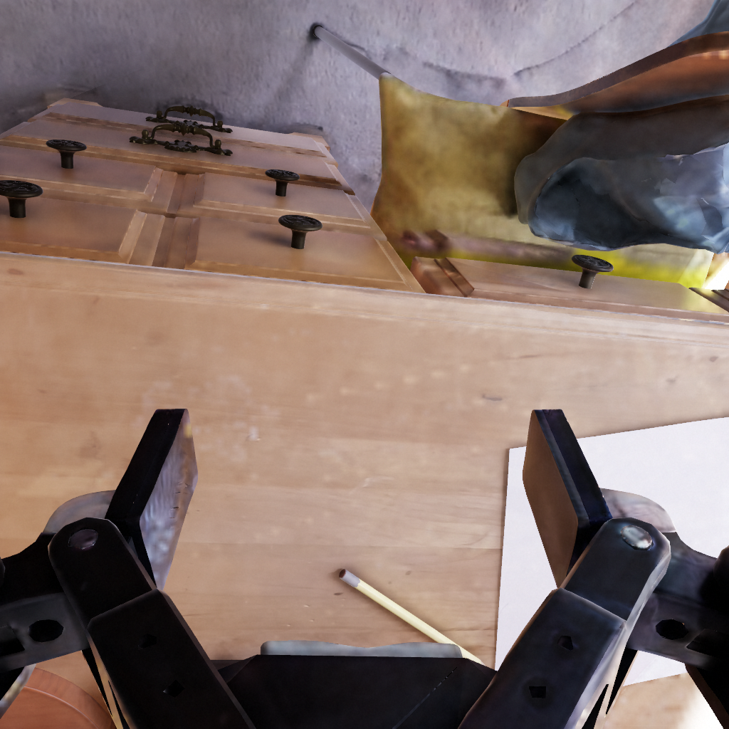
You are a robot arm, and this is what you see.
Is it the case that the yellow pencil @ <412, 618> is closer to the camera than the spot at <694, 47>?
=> Nope.
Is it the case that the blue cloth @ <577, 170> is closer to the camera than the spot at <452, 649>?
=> Nope.
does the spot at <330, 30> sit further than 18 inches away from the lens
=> Yep.
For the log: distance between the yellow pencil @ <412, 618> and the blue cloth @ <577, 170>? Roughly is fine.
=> Around 38 centimeters.
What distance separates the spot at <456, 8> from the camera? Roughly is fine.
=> Around 105 centimeters.
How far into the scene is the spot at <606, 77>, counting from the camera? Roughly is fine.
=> Around 46 centimeters.
